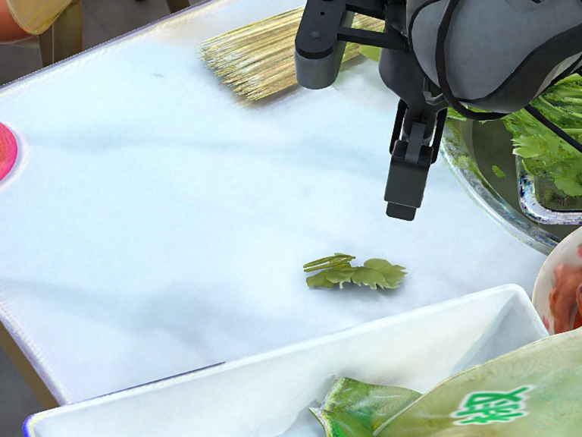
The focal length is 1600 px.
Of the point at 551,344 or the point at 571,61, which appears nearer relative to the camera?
the point at 571,61

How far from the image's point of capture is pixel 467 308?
1.236m

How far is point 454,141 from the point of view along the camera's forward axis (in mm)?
1435

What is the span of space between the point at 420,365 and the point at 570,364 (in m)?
0.130

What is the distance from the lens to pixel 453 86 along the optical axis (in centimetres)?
91.7

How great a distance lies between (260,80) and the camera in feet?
4.741

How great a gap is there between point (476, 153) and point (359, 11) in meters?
0.415

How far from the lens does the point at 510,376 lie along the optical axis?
1.183 metres

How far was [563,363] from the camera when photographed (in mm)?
1170

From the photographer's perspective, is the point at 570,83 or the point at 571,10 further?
the point at 570,83

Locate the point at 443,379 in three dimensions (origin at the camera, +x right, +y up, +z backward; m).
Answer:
(0.120, -0.126, -1.257)

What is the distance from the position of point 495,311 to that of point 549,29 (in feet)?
1.387

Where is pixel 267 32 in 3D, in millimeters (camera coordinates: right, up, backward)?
(-22, 171, -1472)

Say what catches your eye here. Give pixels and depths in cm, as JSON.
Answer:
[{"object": "green herb sprig", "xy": [374, 275], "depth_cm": 131.3}]

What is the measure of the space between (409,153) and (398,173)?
0.056 ft

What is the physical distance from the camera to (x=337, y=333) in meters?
1.213

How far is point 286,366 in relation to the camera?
1208 mm

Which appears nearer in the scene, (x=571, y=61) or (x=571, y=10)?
(x=571, y=10)
